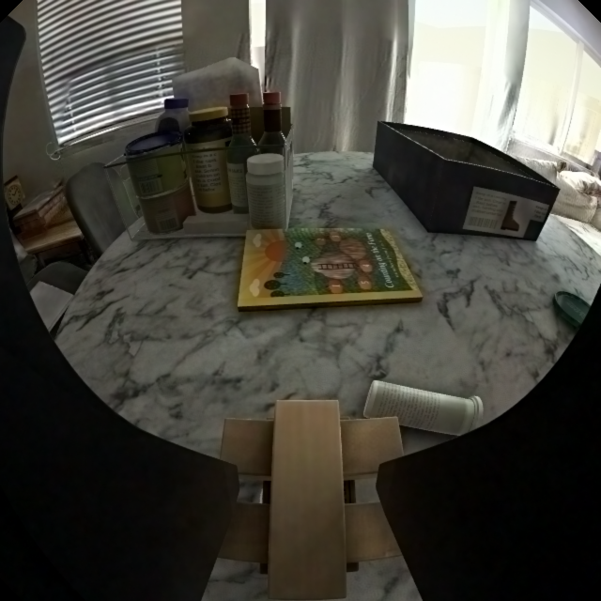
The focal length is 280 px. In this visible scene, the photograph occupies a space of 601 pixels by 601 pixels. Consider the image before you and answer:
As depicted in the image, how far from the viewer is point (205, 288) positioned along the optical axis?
29.9 centimetres

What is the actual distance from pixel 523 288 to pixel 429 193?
19.3 centimetres

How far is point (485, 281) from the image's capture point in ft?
1.025

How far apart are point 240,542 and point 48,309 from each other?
3.165ft

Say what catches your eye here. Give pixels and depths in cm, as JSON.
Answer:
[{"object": "wooden block", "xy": [311, 563], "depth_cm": 6.0}, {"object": "white tube", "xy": [456, 409], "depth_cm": 16.7}, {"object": "clear bin", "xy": [265, 193], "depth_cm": 32.0}, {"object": "dark grey box", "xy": [458, 198], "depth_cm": 34.5}]

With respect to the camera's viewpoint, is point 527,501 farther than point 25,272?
No

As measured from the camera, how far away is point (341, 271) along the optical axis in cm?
30.5

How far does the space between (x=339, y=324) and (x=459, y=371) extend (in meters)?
0.123

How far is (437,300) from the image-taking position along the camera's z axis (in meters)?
0.288

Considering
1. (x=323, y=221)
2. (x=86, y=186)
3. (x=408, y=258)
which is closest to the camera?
(x=408, y=258)

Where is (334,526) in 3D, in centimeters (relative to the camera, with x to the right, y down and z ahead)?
(1.1, 7.2, 6.9)

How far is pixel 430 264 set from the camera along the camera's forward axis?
0.333 m

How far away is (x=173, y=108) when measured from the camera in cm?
32.1

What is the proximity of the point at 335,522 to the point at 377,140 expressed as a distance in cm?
66.1

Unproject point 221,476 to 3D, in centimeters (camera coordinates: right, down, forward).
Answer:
(-2.2, 4.9, 6.5)

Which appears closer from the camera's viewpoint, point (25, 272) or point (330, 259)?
point (330, 259)

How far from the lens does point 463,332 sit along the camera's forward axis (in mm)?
254

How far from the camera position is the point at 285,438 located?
0.092m
